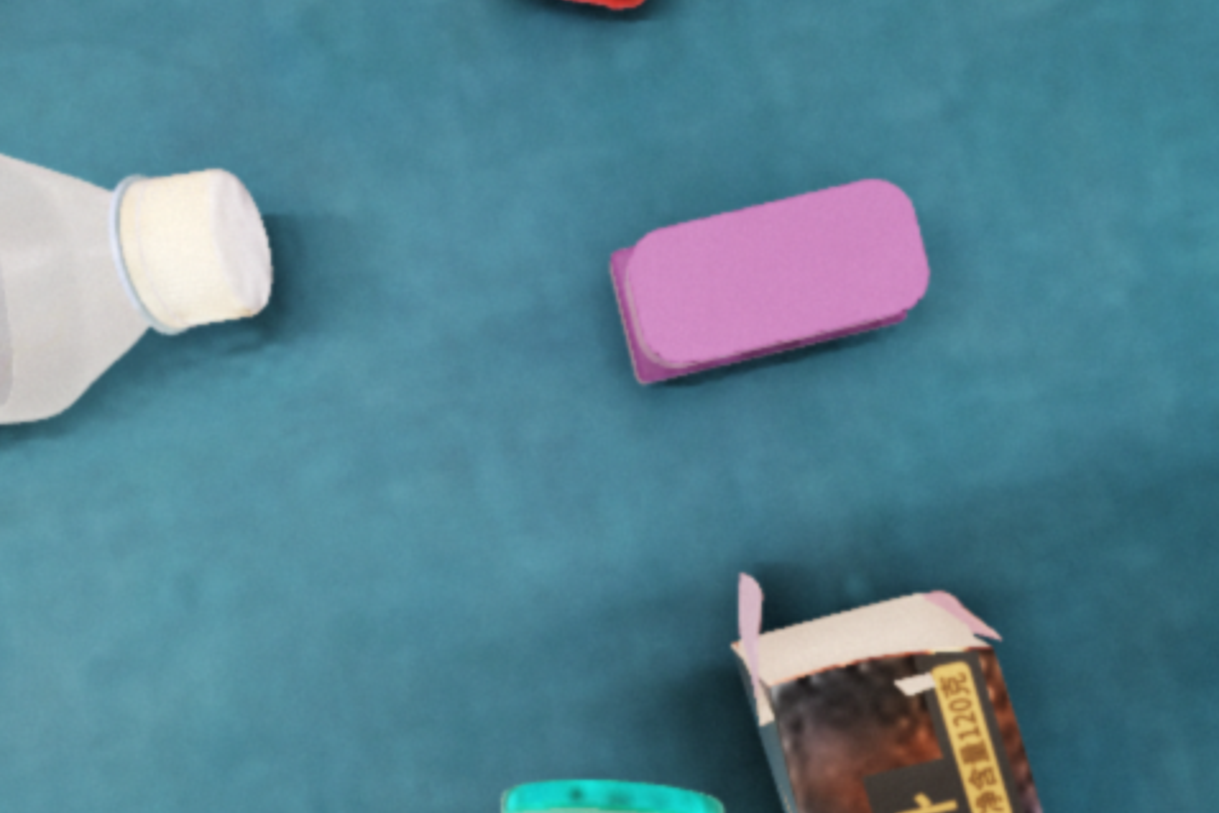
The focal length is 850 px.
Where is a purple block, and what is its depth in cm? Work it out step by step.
Position in the image: (739, 287)
Edges: (621, 313), (922, 241)
Span in the image = √((922 - 621)² + (313 - 241)²) = 309 px
Physical span ≈ 6.8 cm
Distance from the camera = focal length × physical span / span in the image = 850 × 6.8 / 309 = 18.7 cm
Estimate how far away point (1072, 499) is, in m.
0.21
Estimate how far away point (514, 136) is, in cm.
21.9
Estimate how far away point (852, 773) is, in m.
0.18
